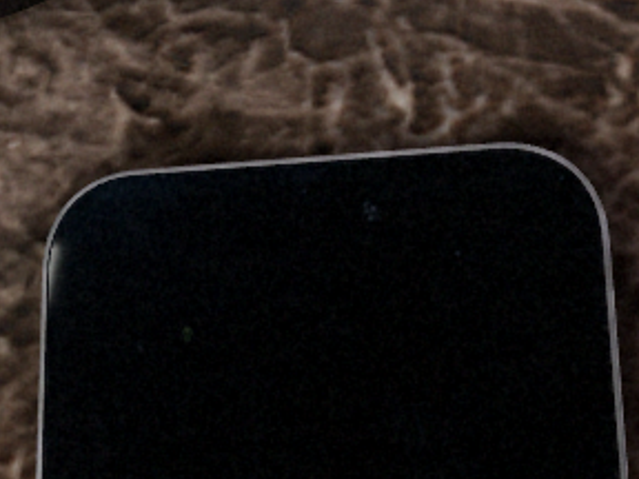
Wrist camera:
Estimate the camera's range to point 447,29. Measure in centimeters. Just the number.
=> 16.5
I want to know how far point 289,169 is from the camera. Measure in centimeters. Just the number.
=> 15.1
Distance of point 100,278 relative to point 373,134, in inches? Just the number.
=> 1.6
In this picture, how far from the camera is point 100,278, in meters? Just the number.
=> 0.152
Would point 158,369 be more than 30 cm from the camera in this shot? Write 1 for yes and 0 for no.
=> 0
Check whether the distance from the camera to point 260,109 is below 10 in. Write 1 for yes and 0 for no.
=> 1
